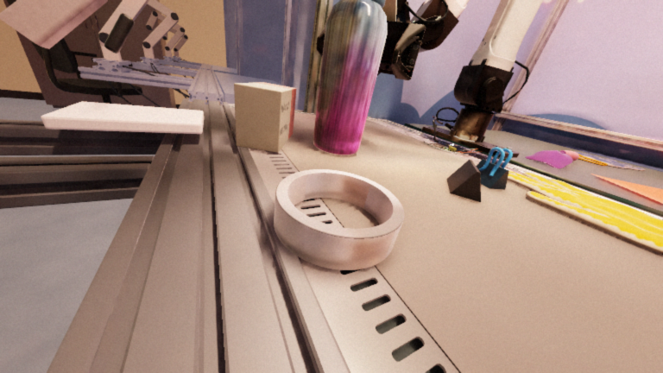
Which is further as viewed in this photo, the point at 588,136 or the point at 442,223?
the point at 588,136

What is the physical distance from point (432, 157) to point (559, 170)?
12.77 inches

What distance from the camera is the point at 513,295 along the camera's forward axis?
0.125 m

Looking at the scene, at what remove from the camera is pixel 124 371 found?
0.069m

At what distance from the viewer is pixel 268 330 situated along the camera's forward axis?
0.283 feet

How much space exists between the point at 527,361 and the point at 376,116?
72.9cm

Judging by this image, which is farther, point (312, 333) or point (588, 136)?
point (588, 136)

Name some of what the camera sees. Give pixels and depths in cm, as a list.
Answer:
- drinking bottle (342,67): 24.7 cm
- black triangular block (463,180): 23.8 cm
- small carton (273,106): 24.1 cm
- binder clip (490,170): 28.5 cm
- purple shovel (556,161): 48.3 cm
- yellow glove (629,228): 21.4 cm

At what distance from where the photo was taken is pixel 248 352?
0.078 m

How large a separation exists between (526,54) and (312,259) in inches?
53.33

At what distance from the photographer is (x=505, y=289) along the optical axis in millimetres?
128

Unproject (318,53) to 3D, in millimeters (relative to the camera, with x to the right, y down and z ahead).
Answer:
(-33, -322, 518)

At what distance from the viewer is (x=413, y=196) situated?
0.222 meters

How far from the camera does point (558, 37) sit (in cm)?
88.9

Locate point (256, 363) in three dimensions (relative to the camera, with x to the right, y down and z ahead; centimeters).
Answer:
(-2.7, 6.3, 7.6)

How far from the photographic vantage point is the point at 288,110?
0.955ft

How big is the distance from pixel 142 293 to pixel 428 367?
12.3 centimetres

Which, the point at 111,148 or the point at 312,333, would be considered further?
the point at 111,148
